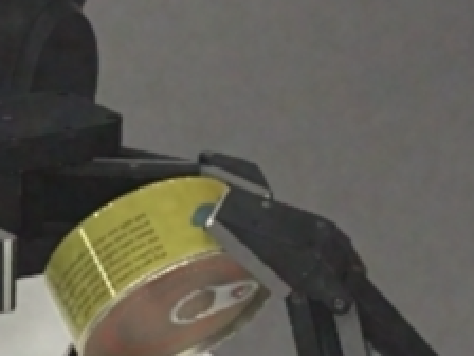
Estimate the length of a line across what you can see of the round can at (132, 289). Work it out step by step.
Actual size ~ 6.4 cm
Endpoints: (63, 322), (222, 248)
Apparent size = sqrt((222 - 63)**2 + (322 - 248)**2) = 175 px
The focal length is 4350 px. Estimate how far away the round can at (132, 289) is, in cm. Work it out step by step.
Depth = focal length * actual size / apparent size = 4350 * 6.4 / 175 = 159.1 cm
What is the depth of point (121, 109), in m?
3.113
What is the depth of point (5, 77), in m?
1.709
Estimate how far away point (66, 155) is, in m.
1.571
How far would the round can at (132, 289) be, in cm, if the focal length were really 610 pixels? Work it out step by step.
Depth = focal length * actual size / apparent size = 610 * 6.4 / 175 = 22.3 cm
